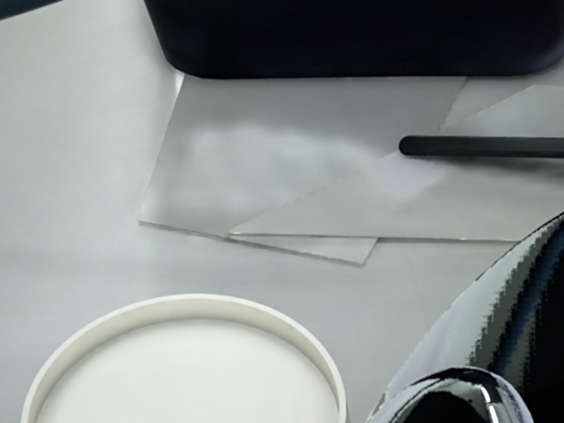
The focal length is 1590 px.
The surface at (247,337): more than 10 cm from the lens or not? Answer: yes
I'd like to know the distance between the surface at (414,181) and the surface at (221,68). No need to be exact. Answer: 8 cm
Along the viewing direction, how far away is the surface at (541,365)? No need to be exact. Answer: 23 cm
